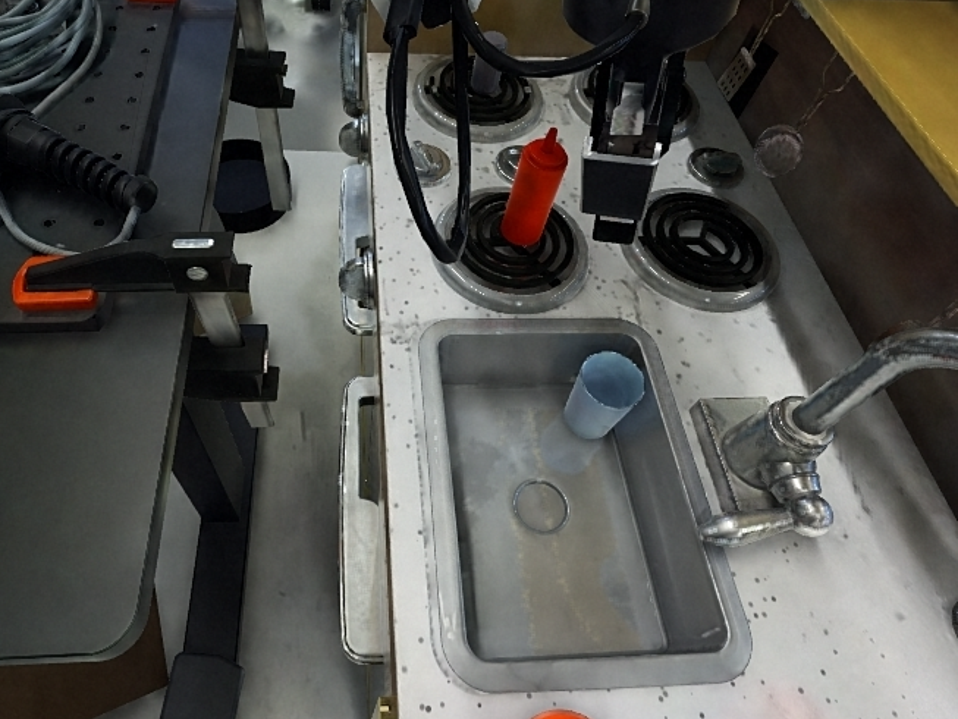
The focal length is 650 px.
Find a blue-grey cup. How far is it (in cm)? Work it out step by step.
Pixel: (602, 389)
Edges: (567, 425), (632, 361)
Span in the image = sqrt((632 - 567)**2 + (425 - 361)**2) = 91 px
Physical span ~ 7.4 cm
Depth = focal length * physical span / span in the image = 650 * 7.4 / 91 = 52.9 cm
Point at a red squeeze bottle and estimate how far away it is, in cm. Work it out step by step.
Pixel: (527, 212)
Edges: (513, 179), (557, 193)
Span in the image = sqrt((557 - 513)**2 + (193 - 179)**2) = 46 px
Physical span ~ 3.4 cm
Depth = focal length * physical span / span in the image = 650 * 3.4 / 46 = 48.0 cm
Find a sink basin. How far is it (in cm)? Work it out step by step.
Pixel: (567, 581)
Edges: (571, 318), (600, 689)
Span in the image = sqrt((600 - 571)**2 + (689 - 318)**2) = 372 px
Physical span ~ 25.0 cm
Depth = focal length * physical span / span in the image = 650 * 25.0 / 372 = 43.7 cm
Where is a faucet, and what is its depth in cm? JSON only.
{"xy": [850, 380], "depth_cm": 34.4}
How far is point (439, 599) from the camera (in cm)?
38.8
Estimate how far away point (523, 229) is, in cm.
51.4
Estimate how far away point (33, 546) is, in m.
0.257
